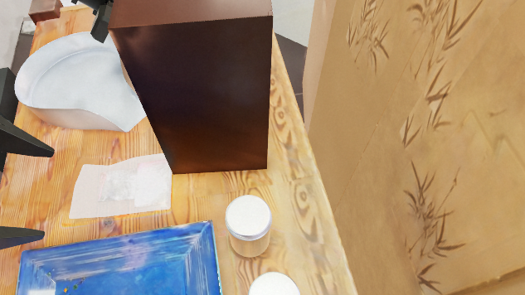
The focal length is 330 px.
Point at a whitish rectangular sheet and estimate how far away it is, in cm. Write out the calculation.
Location: (120, 196)
Edge pixels: (73, 192), (171, 180)
Apparent size = sqrt((171 - 73)^2 + (192 - 180)^2) = 99 px
True size: about 18.4 cm
Depth = focal length * true size / apparent size = 330 * 18.4 / 99 = 61.3 cm
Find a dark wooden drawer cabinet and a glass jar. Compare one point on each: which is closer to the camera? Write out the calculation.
Dark wooden drawer cabinet: pixel (183, 75), depth: about 40.3 cm
Glass jar: pixel (246, 249), depth: about 48.9 cm
Comparison: 40.3 < 48.9
Closer: dark wooden drawer cabinet
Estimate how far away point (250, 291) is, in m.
0.404
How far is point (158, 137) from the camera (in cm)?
51.0
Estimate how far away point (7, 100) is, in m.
0.754
